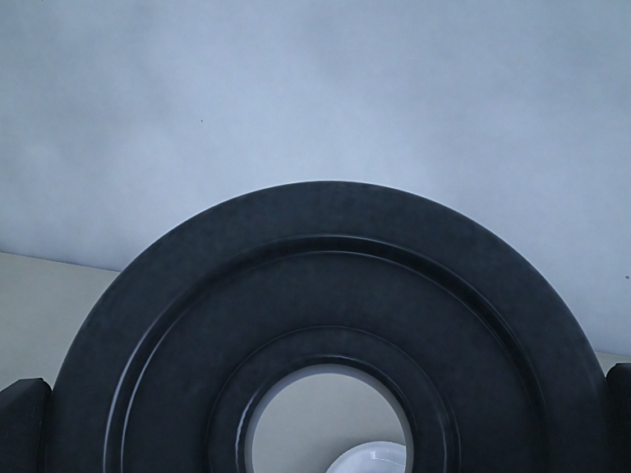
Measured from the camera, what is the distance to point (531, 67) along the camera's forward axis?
39.3 cm

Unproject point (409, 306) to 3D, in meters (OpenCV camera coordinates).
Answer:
(0.016, 0.012, 0.123)

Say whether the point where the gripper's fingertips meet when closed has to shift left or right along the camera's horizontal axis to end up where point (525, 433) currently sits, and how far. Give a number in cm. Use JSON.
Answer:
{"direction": "right", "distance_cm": 3.1}

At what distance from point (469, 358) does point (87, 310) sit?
2.137ft

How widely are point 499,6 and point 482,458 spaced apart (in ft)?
1.04

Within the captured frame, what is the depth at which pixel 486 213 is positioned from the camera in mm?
466

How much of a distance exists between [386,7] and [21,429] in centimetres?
35.7

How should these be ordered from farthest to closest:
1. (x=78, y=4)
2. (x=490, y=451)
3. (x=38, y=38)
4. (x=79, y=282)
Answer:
1. (x=79, y=282)
2. (x=38, y=38)
3. (x=78, y=4)
4. (x=490, y=451)

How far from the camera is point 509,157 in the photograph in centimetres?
43.3

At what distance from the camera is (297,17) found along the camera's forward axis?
1.490ft

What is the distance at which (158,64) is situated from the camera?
0.55m

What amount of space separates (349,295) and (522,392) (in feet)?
0.10

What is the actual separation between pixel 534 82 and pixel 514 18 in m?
0.04

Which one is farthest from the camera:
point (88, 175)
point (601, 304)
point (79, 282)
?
point (79, 282)

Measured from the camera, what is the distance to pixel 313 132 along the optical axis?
19.85 inches

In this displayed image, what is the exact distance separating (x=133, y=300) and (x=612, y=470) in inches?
3.15

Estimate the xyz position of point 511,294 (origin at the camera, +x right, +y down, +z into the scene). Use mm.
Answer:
(32, 10, 120)

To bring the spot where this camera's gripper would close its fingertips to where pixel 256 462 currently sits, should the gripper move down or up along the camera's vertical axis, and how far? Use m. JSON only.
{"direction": "down", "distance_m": 0.121}

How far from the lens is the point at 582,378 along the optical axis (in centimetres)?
11.5

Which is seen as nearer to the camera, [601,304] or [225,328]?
[225,328]

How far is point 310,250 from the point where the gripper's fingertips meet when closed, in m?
0.03

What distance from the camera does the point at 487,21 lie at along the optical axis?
1.280 ft

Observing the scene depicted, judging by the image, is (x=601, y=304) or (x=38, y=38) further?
(x=38, y=38)

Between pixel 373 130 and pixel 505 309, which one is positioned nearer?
pixel 505 309

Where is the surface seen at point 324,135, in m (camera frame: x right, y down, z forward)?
(0.006, -0.069, 0.501)

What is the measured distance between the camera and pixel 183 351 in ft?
0.40

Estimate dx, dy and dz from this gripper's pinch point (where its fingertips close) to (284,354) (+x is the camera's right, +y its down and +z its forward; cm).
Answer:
(-0.7, -1.3, -0.8)
